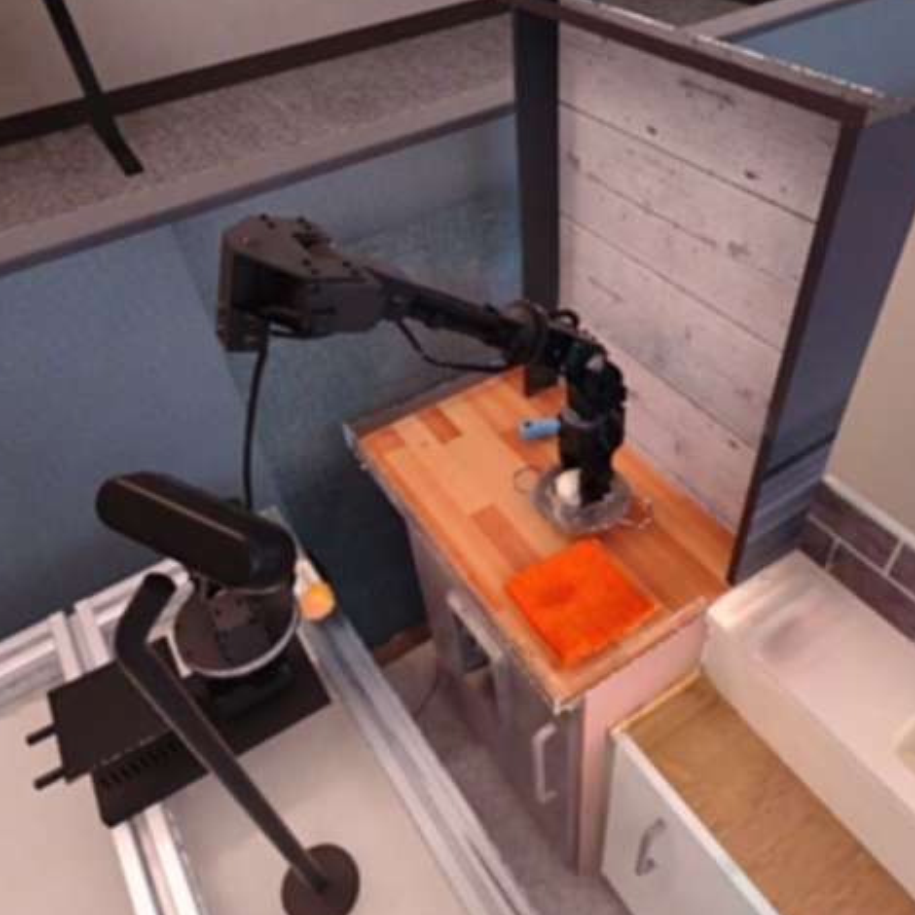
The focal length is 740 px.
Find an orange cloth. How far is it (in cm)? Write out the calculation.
Position in the image: (583, 588)
Edges: (533, 630), (621, 568)
Size in pixels = sqrt((621 - 533)^2 + (630 - 568)^2) = 108 px
Real size: about 10.4 cm
Distance = focal length * real size / size in pixels = 740 * 10.4 / 108 = 71.3 cm
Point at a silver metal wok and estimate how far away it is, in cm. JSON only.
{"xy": [542, 499], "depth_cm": 77.3}
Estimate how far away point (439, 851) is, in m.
0.56
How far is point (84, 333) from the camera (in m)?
0.69
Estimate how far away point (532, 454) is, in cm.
83.8
